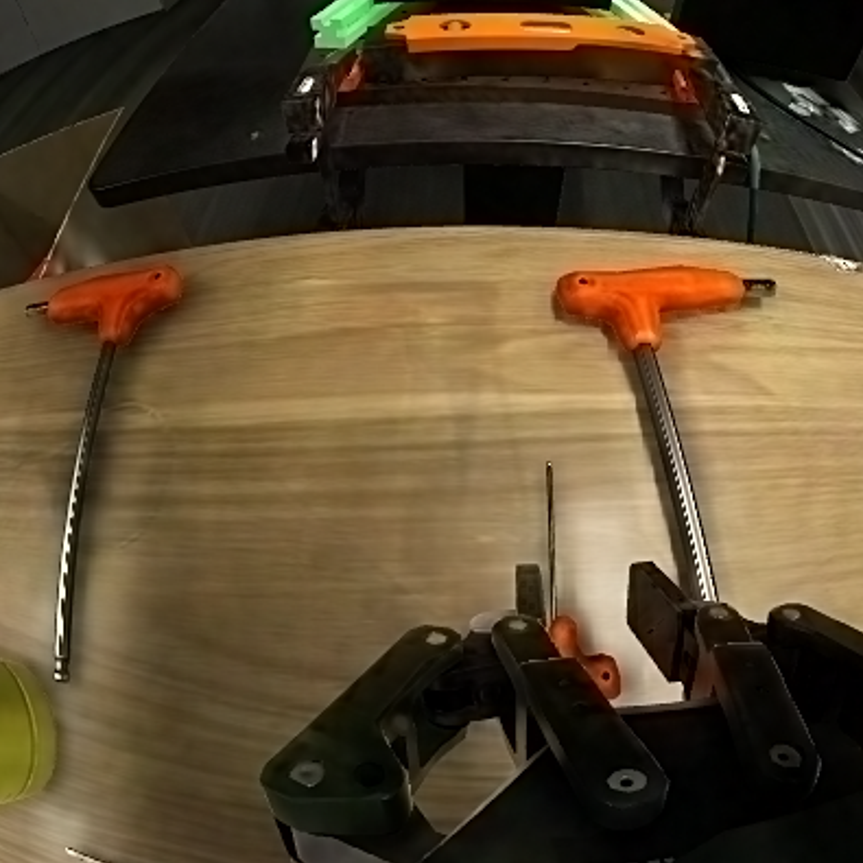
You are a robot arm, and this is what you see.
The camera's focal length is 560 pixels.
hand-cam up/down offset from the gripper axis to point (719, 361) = 2.7 inches up.
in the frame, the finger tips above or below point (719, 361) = Below.
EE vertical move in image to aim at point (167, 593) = Down.
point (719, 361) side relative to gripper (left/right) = Right.
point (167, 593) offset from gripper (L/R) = 6.7 inches left.
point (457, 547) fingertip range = 2.7 inches.
